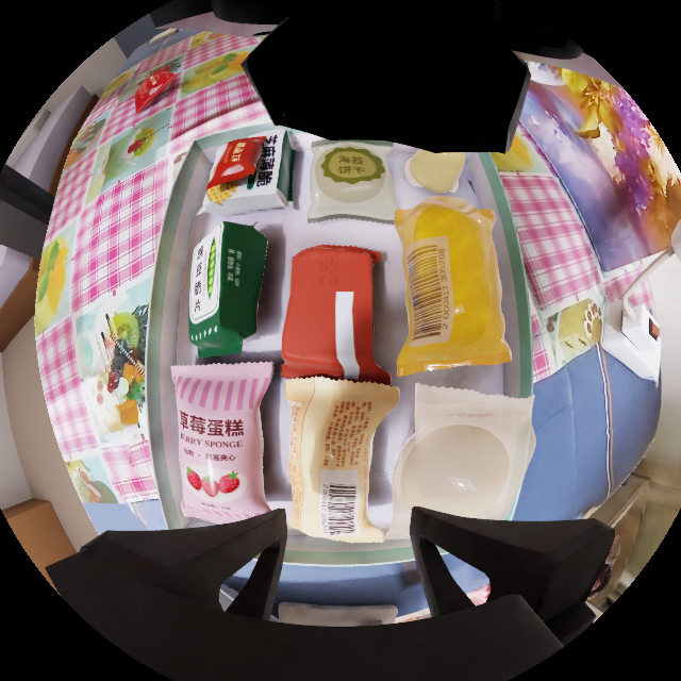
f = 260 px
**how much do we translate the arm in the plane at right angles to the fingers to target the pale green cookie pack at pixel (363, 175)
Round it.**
Right 0.01 m, then up 0.18 m.

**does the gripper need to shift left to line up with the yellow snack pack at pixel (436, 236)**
No.

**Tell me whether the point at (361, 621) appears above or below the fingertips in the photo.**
Below.

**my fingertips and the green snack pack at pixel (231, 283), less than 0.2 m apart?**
Yes.

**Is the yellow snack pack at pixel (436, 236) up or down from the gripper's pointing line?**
Up.

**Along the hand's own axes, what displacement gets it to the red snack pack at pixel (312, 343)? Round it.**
Left 0.02 m, then up 0.08 m, then forward 0.03 m.

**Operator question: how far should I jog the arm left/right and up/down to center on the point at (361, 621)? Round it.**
Right 0.01 m, then down 0.17 m.

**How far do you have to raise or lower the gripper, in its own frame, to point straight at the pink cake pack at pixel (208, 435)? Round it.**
Up 0.03 m.

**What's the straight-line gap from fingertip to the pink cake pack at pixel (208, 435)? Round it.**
~0.08 m.

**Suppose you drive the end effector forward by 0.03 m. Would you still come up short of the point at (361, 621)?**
Yes.

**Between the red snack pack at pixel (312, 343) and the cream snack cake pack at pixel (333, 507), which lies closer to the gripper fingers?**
The cream snack cake pack.

